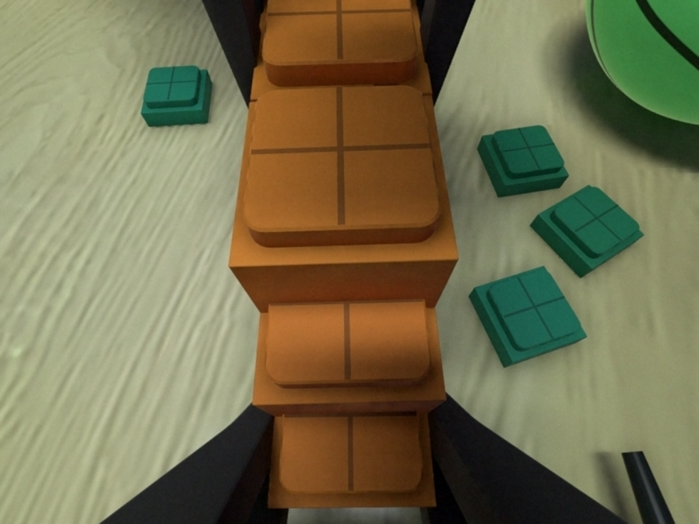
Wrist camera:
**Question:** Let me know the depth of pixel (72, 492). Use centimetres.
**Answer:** It's 13.4 cm away.

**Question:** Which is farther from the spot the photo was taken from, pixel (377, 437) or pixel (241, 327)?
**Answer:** My answer is pixel (241, 327).

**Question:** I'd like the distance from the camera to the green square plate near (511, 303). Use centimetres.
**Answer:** 14.8 cm.

